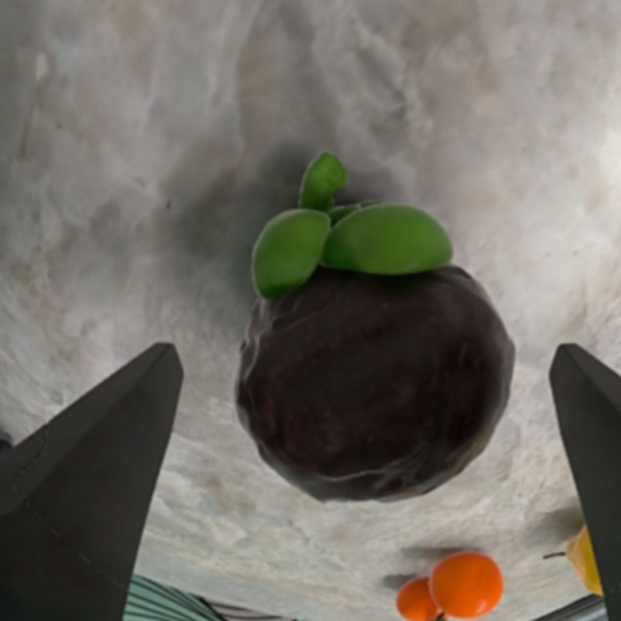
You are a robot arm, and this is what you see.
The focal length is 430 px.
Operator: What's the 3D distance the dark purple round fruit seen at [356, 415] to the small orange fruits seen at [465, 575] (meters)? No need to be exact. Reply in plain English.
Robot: Straight line: 0.19 m.
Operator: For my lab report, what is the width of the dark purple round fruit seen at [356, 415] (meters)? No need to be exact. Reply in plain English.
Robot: 0.05 m or so.
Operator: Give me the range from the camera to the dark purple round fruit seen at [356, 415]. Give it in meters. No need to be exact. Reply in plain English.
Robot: Close to 0.07 m.
